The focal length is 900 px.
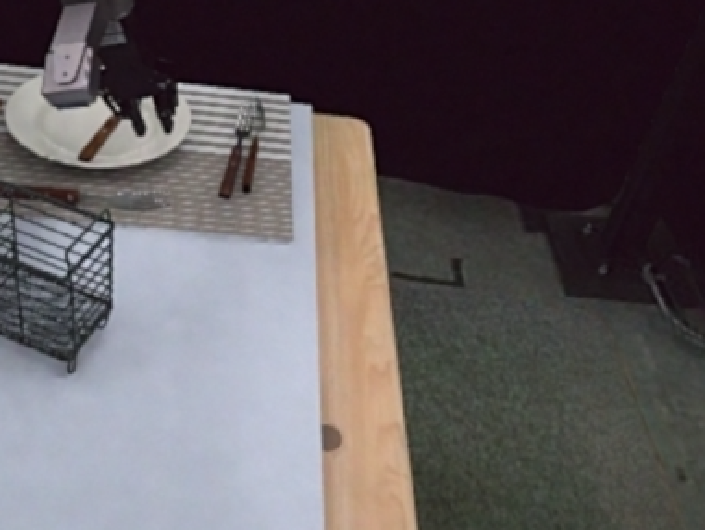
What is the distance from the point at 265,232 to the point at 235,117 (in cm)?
22.9

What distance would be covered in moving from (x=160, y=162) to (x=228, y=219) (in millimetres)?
128

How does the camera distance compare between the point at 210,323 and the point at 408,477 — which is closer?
the point at 408,477

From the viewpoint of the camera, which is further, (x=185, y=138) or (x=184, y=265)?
(x=185, y=138)

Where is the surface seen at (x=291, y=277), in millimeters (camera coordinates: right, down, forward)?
(-65, 13, 946)

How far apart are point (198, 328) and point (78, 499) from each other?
218mm

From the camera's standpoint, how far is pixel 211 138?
1.108 meters

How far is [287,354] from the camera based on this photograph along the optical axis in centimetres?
86.1

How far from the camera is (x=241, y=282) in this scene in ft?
3.038

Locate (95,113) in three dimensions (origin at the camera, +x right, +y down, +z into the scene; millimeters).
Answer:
(-318, -186, 1100)

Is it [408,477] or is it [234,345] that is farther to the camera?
[234,345]

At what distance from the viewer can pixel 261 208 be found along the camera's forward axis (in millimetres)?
1020

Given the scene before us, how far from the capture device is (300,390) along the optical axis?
83.0 cm

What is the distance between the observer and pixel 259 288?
924mm

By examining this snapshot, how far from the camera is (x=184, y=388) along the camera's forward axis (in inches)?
31.78

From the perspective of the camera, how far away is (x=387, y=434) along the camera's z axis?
0.833m

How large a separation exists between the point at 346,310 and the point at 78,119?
421mm
